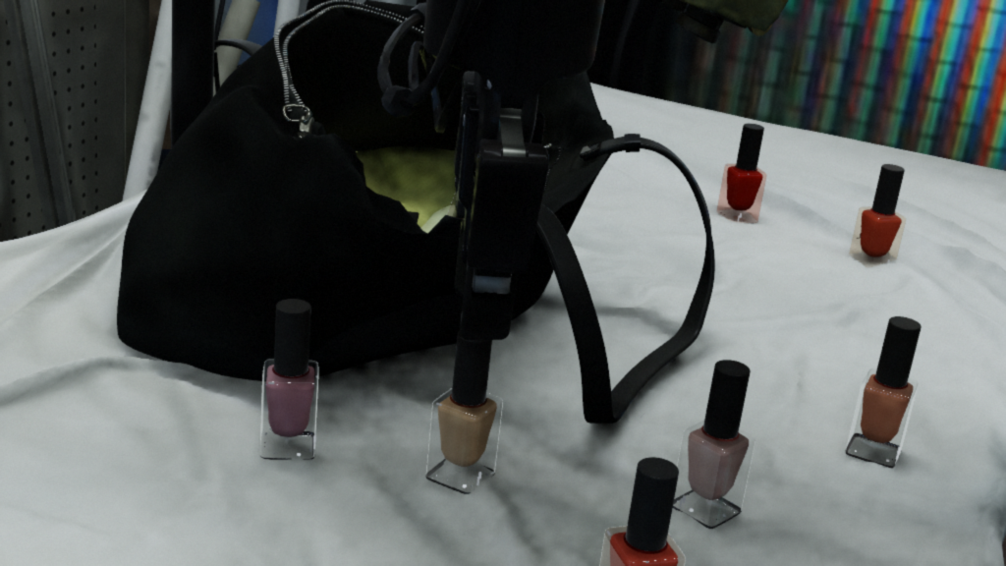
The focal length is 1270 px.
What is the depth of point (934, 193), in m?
1.165
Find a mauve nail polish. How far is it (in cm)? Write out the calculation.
Pixel: (716, 473)
Edge pixels: (701, 524), (719, 438)
Span in pixels = √((719 − 701)² + (524 − 438)²) = 88 px
Actual span ≈ 4.5 cm
Distance from the camera = focal length × actual span ÷ span in pixels = 1270 × 4.5 ÷ 88 = 64.9 cm
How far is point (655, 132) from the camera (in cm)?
127.0
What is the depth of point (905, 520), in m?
0.638
